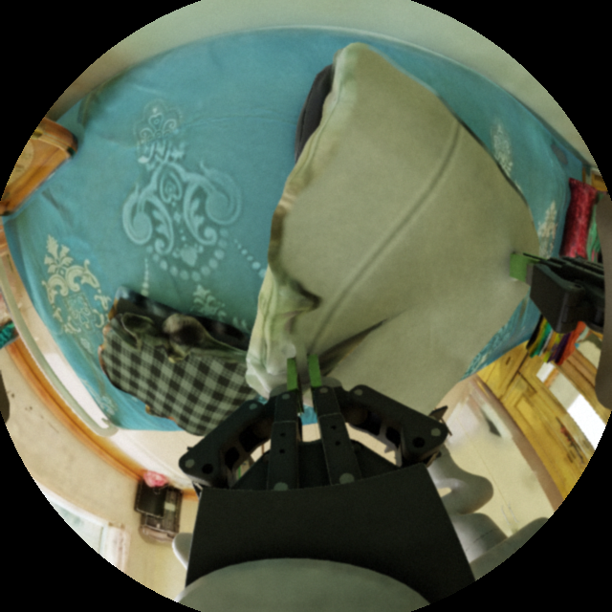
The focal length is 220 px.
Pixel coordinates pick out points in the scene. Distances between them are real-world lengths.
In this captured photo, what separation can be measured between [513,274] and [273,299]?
221 millimetres

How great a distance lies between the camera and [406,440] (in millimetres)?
79

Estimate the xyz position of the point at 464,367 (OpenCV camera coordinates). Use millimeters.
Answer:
(188, 73, 211)

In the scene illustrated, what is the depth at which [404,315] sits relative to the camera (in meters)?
0.176

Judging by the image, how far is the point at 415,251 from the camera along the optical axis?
0.153 metres

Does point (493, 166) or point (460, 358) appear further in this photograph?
point (460, 358)

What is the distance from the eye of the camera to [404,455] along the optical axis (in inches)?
3.02

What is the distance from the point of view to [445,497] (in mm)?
385

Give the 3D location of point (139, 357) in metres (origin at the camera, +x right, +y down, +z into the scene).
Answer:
(-0.291, 0.089, 0.306)

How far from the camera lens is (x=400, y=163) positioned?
12.5 cm

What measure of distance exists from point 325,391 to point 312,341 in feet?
0.182

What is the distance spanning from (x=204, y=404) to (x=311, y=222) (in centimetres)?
38.0

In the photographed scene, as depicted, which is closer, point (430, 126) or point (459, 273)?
point (430, 126)

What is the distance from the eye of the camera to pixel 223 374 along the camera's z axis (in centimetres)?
34.2

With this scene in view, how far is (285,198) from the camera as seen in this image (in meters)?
0.143

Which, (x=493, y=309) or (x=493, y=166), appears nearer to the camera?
(x=493, y=166)

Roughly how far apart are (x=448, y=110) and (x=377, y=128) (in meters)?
0.090
